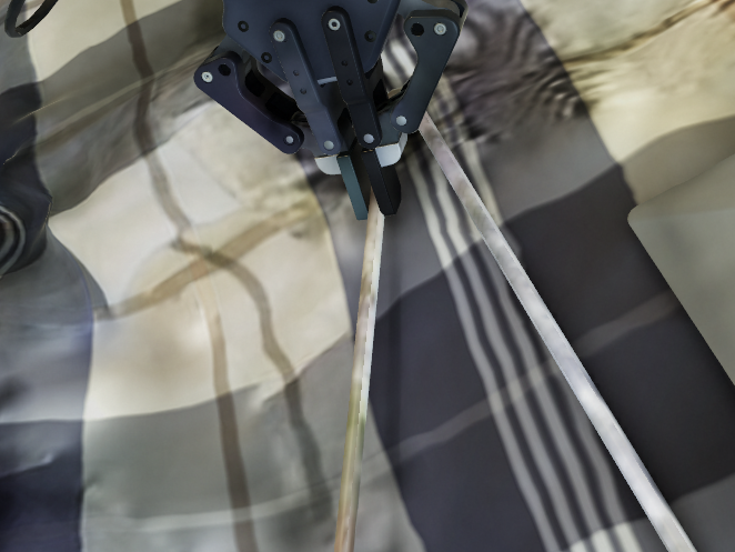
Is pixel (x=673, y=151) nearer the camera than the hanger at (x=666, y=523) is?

no

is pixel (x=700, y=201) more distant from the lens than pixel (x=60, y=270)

no

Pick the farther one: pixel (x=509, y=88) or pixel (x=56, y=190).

pixel (x=56, y=190)

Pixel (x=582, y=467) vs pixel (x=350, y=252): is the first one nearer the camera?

yes

